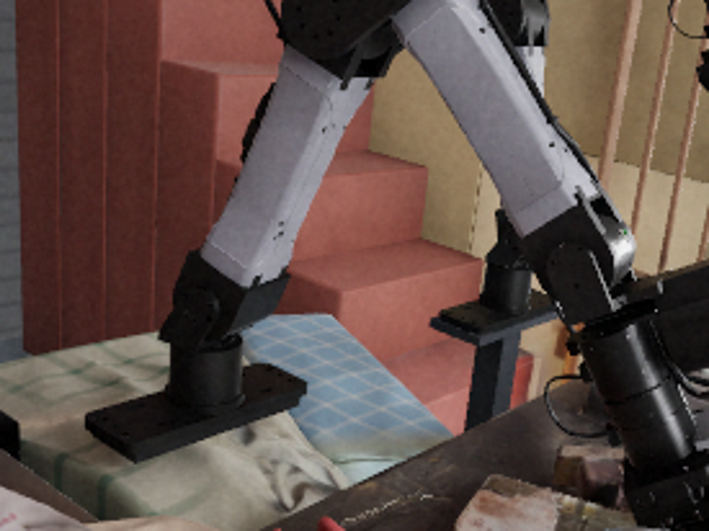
The surface at (460,181) has a depth from the camera of 2.29 m.
The distance from the surface at (382,491) to the surface at (413,357) is 1.37 m.
Along the camera's viewing axis, the surface at (174,106) is 2.21 m out.
From where the picture was taken, the surface at (491,104) is about 0.62 m away.
The distance from the camera to the surface at (681,99) comes out to 1.84 m.
The surface at (413,357) has a depth from the camera of 2.11 m.
